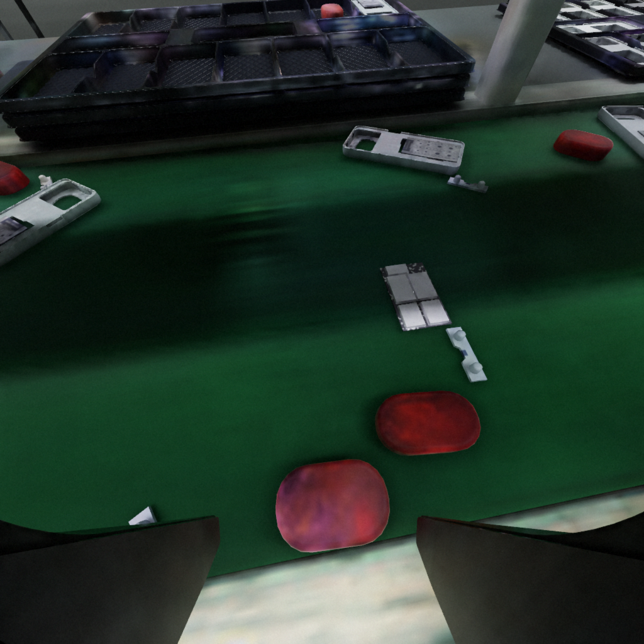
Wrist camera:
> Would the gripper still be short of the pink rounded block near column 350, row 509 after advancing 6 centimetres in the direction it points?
no
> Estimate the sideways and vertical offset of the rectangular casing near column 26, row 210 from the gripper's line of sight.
29.7 centimetres to the left / 16.4 centimetres up
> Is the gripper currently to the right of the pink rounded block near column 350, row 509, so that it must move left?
no
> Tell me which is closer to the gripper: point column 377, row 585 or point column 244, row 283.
point column 377, row 585
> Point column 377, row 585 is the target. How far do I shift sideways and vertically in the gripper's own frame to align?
2.8 centimetres to the right / 5.1 centimetres down
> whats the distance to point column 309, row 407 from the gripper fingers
7.4 centimetres
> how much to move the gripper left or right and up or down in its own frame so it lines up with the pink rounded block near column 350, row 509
1.6 centimetres to the right / 2.0 centimetres down
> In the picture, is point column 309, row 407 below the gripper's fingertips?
no
